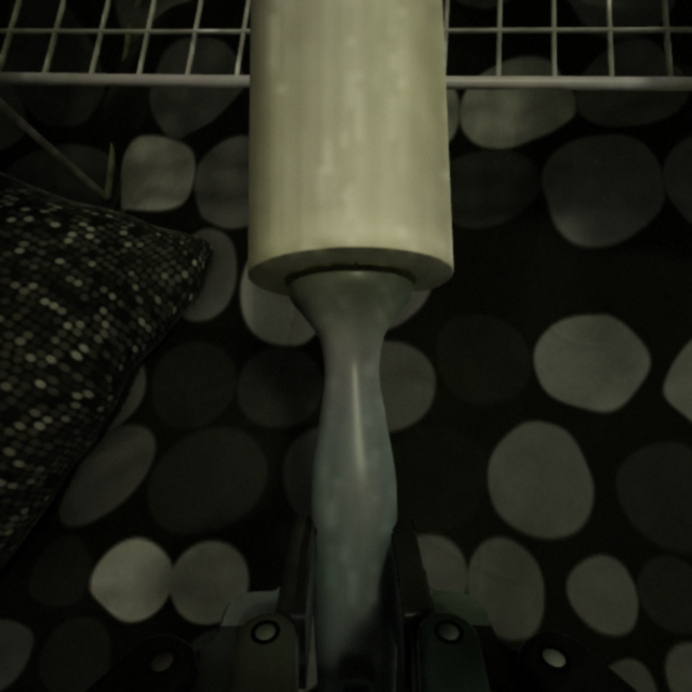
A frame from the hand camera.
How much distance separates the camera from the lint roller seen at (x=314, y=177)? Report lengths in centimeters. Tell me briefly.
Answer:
Close to 11.3 centimetres.
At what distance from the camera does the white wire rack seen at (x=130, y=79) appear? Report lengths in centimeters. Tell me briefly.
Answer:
Around 24.4 centimetres.
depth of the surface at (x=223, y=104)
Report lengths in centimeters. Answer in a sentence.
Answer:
It's about 40.1 centimetres away.
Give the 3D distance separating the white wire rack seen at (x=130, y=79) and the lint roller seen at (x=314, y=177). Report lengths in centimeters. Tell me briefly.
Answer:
Roughly 19.7 centimetres.
